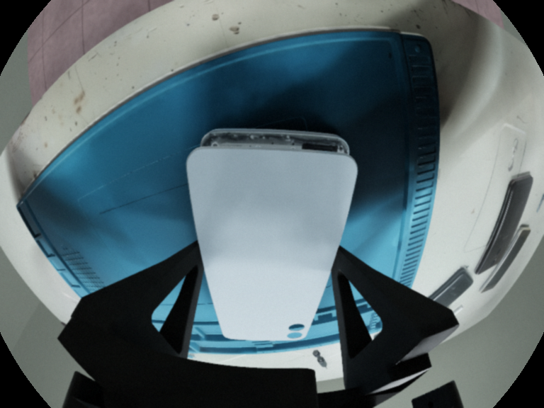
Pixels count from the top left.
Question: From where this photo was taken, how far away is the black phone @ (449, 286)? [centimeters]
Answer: 17.4 cm

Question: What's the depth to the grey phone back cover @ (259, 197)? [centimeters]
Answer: 9.1 cm

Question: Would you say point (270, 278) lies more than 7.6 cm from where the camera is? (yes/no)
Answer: yes

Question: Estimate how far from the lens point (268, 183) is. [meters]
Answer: 0.088 m

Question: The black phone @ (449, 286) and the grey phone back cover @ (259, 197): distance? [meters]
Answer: 0.260 m

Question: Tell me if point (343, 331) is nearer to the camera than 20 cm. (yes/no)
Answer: yes

